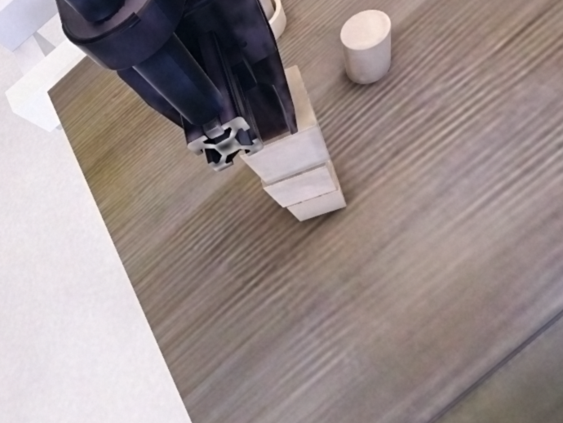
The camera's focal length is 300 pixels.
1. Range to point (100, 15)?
0.029 metres
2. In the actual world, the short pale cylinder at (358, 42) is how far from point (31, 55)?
0.495 metres
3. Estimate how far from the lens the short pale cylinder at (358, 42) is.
0.173 metres
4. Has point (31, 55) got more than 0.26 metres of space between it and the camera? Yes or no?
yes
